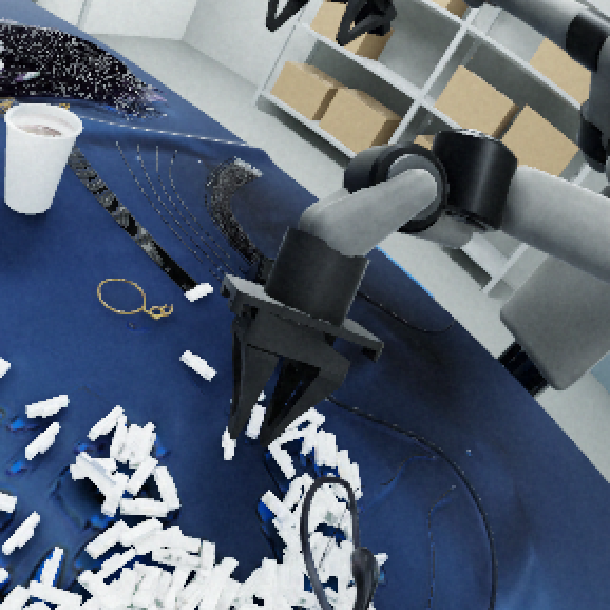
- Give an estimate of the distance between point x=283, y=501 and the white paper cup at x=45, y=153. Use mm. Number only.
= 342
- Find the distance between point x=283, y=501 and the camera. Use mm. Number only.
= 334
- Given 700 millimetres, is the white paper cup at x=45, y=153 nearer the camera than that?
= yes
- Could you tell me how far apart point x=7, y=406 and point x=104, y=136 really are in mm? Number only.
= 419
